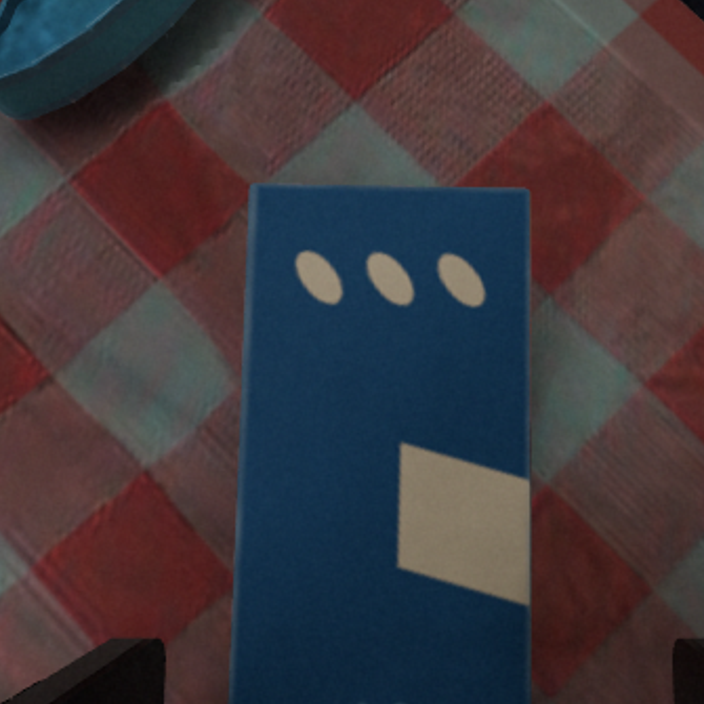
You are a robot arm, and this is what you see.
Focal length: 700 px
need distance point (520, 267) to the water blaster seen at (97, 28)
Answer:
Approx. 0.108 m
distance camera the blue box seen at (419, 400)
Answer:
Approx. 0.096 m
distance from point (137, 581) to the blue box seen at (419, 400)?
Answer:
Approx. 0.093 m
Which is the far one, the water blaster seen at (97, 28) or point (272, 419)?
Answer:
The water blaster seen at (97, 28)
